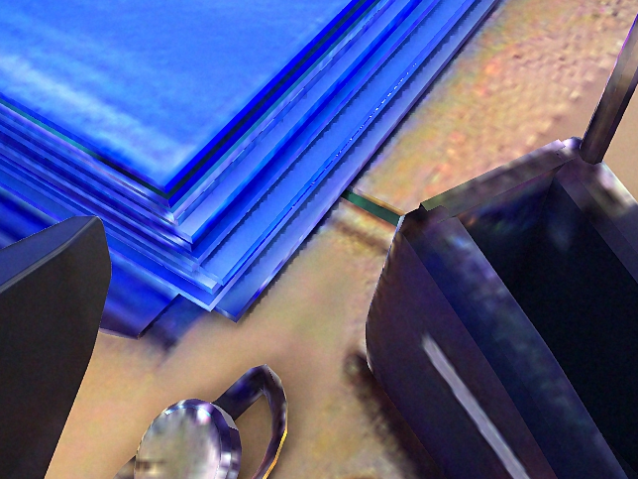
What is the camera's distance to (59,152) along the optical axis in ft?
0.889

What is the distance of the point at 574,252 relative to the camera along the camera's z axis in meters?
0.225

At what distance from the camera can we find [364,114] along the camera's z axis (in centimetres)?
32.9

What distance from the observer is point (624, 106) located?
20.2cm

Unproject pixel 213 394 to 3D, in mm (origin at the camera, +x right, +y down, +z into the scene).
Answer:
(-41, 60, 276)

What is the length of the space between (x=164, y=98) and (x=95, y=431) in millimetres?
128

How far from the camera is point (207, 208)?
268 millimetres

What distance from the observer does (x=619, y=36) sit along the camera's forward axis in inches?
16.58

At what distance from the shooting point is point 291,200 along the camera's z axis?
0.975 feet

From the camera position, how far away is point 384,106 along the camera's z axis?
362 millimetres

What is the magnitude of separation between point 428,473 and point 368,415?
0.101 feet

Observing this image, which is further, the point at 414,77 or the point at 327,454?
the point at 414,77

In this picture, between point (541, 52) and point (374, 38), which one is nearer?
point (374, 38)

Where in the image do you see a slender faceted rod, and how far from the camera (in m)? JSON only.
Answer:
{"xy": [618, 86], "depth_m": 0.196}

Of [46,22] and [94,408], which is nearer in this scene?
[94,408]

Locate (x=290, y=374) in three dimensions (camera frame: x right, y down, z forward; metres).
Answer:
(-0.011, 0.053, 0.281)

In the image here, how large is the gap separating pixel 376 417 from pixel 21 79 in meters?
0.187

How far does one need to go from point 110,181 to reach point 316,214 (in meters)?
0.093
